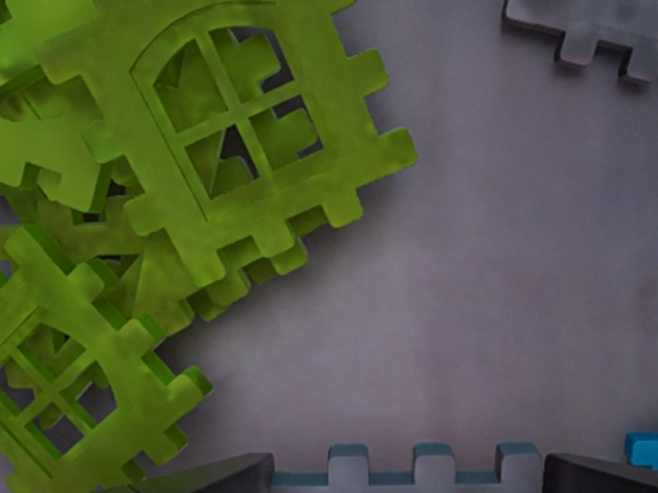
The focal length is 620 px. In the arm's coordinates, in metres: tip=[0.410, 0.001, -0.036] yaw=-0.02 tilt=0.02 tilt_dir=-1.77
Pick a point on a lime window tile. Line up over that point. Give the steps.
Lime window tile: pixel (0, 426)
Going straight down, the gripper lands at: (404, 378)
Error right in the picture ≈ -0.088 m
Error up in the picture ≈ -0.003 m
Picture right, in the arm's axes = (cos(yaw), sin(yaw)) = (cos(-0.02), sin(-0.02)) = (1.000, -0.020)
Picture up, in the arm's axes = (-sin(yaw), cos(yaw)) = (0.020, 1.000)
Move = error right * picture right + error up * picture up = -0.088 * (1.000, -0.020) + (-0.003) * (0.020, 1.000) = (-0.088, -0.001) m
New position = tip + move = (0.410, 0.001) + (-0.088, -0.001) = (0.322, 0.000) m
Distance to move = sqrt((-0.088)^2 + (-0.001)^2) = 0.088 m
Lined up before moving (within 0.02 m)? 0.088 >= 0.02, so no
